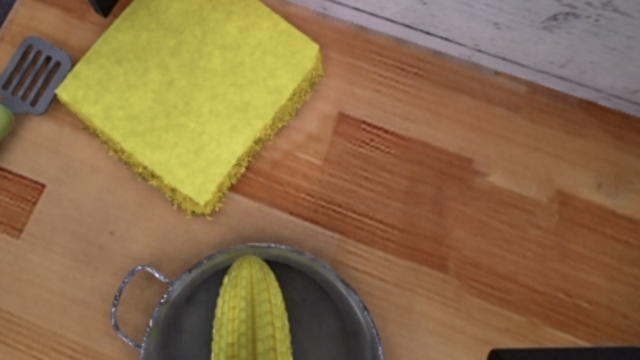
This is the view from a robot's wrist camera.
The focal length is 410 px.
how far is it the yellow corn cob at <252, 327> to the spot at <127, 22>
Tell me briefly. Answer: Close to 166 millimetres.
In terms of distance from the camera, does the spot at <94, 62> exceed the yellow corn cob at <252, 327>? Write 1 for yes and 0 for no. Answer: 1
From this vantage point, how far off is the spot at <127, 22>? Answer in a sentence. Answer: Its depth is about 200 millimetres.
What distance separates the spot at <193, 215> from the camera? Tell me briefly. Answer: 196 millimetres.
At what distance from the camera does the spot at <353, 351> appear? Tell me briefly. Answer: 203 millimetres.
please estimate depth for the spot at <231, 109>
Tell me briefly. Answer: 203 millimetres, roughly.
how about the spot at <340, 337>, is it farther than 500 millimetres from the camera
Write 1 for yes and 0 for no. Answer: 0
